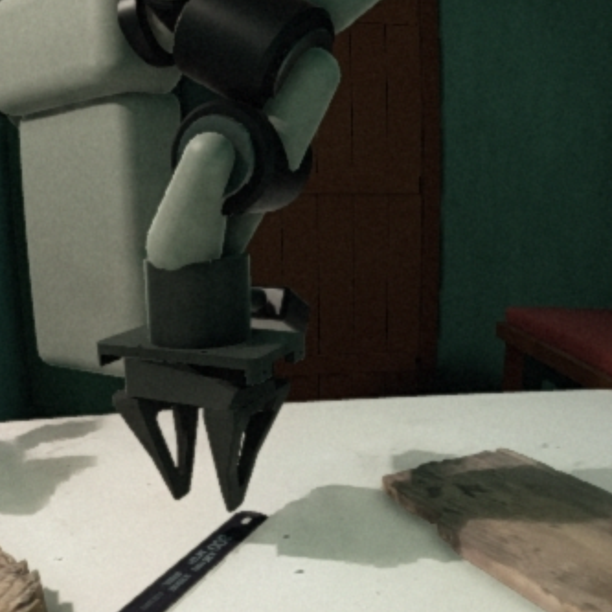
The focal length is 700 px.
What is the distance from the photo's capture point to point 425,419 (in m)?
0.649

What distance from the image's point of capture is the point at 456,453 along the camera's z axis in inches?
22.30

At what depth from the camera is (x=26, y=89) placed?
63.0 centimetres

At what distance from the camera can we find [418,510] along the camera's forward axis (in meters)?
0.450

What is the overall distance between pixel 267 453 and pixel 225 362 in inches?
9.60

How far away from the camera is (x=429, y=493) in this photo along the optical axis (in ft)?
1.524

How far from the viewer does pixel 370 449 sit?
0.575 m

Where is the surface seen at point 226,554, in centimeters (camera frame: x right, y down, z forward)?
(-4.7, 14.9, 39.9)

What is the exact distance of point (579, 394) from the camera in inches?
29.10

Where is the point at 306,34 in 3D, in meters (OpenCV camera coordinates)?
(0.001, -0.129, 0.314)

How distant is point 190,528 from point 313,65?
29.5 centimetres

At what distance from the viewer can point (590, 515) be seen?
1.403ft

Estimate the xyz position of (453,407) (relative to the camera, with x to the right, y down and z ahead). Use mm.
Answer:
(148, 98, 688)

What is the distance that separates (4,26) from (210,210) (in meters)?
0.463

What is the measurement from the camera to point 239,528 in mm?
432
